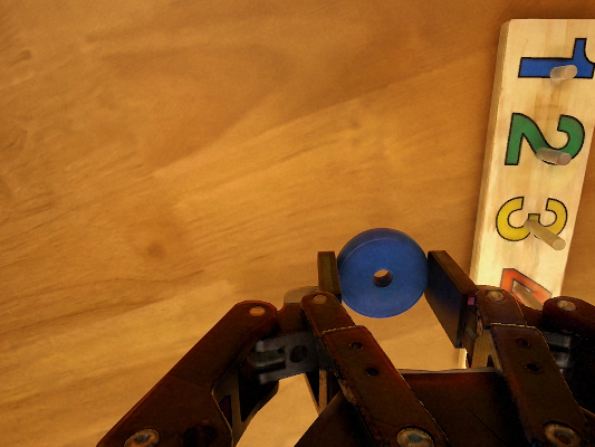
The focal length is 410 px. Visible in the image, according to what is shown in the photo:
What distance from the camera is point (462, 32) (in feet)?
0.696

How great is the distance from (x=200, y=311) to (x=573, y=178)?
0.774ft

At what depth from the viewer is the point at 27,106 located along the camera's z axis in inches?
9.11

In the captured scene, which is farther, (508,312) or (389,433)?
(508,312)

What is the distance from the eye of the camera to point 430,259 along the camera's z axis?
0.160 meters

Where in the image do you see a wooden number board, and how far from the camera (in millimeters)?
(512, 203), 226 millimeters

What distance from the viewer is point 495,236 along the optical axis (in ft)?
0.762

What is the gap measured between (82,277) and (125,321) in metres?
0.038

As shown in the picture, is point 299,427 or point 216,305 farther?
point 299,427

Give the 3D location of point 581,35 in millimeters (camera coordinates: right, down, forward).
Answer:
(143, -95, 199)

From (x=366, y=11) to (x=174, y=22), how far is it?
0.329 ft

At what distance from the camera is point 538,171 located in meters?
0.220

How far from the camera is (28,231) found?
0.253 meters

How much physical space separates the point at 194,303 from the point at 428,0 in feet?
0.724

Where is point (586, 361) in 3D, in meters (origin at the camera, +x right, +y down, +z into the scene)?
(0.086, 0.041, 0.117)

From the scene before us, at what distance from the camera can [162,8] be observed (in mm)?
214

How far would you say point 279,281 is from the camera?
25.8 cm

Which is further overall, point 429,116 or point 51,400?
point 51,400
